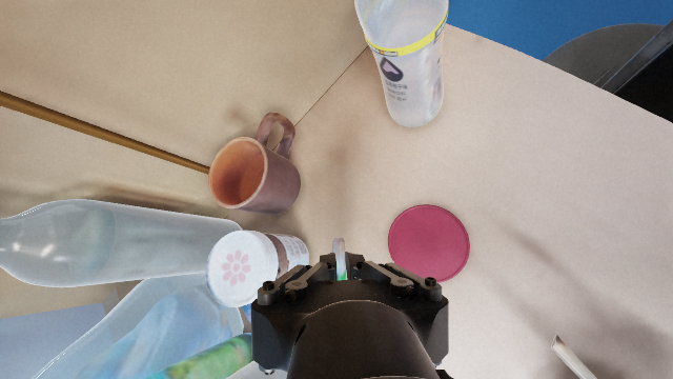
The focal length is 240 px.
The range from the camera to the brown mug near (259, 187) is 29.5 cm.
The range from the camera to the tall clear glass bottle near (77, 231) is 21.0 cm.
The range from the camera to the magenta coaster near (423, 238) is 29.7 cm.
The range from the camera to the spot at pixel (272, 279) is 25.8 cm.
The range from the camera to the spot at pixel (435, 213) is 29.8 cm.
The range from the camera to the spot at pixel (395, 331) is 7.4 cm.
